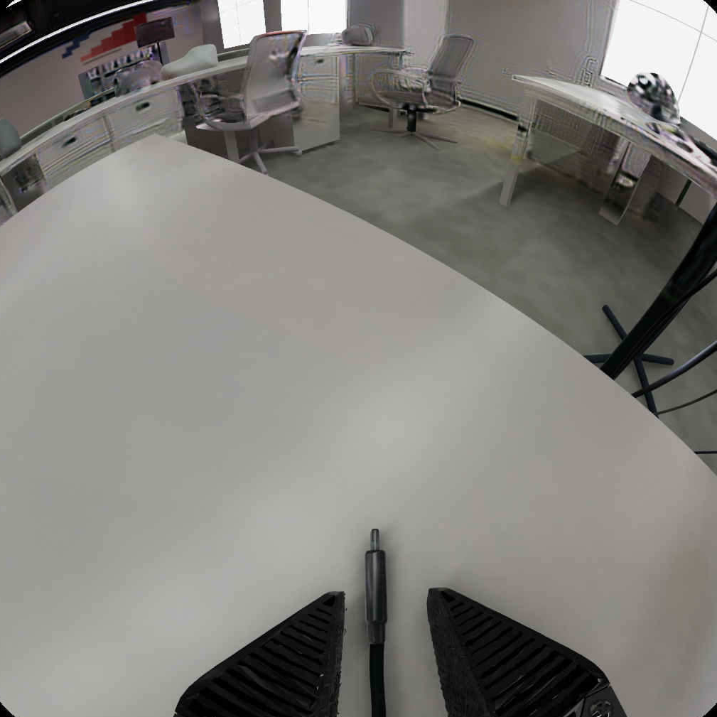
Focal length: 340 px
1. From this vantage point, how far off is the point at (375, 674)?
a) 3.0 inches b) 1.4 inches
a) 3.0 inches
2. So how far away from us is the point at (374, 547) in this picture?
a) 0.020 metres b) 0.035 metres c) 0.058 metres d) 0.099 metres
d) 0.099 metres
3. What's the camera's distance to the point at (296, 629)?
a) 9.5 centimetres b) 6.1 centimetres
b) 6.1 centimetres
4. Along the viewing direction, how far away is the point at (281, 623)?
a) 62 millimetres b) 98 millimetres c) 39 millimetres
a) 62 millimetres
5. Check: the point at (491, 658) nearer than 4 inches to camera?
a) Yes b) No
a) Yes
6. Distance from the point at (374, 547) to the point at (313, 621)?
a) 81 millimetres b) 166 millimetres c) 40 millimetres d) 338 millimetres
c) 40 millimetres
